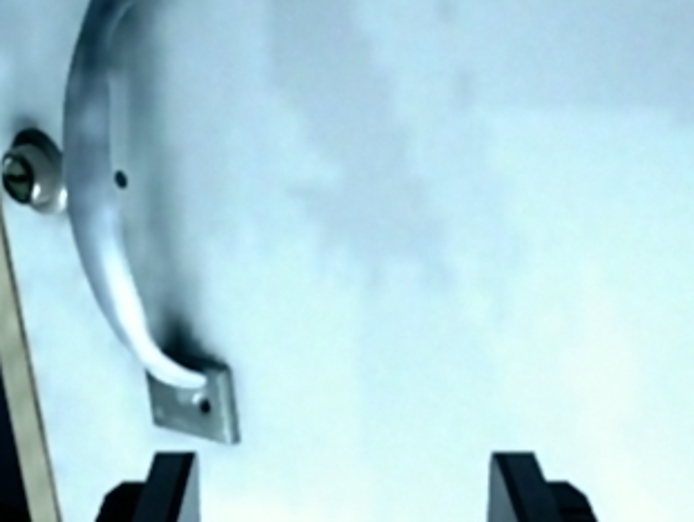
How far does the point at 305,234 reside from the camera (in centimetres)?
29.7

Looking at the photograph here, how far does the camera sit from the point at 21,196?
1.132 feet

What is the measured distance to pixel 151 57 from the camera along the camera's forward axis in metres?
0.311

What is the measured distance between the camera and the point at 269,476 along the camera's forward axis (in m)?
0.328

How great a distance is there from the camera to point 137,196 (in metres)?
0.328

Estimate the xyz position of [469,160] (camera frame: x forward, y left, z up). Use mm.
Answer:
(264, -25, 20)

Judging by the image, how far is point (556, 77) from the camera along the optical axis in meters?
0.247

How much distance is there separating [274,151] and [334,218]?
0.070 feet

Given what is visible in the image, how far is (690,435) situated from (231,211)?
0.394 ft

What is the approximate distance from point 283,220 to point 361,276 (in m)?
0.024

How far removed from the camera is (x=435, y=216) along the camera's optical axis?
0.896 ft

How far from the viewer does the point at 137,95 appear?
31.7cm

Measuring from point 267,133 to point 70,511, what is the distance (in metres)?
0.155

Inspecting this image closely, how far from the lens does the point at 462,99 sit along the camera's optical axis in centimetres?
26.1

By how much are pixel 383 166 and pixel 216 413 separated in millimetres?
88

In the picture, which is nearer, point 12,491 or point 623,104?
point 623,104

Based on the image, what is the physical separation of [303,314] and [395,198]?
42 millimetres

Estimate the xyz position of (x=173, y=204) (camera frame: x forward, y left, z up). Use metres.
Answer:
(0.321, 0.043, 0.014)

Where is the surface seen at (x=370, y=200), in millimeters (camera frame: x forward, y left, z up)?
(282, -5, 13)
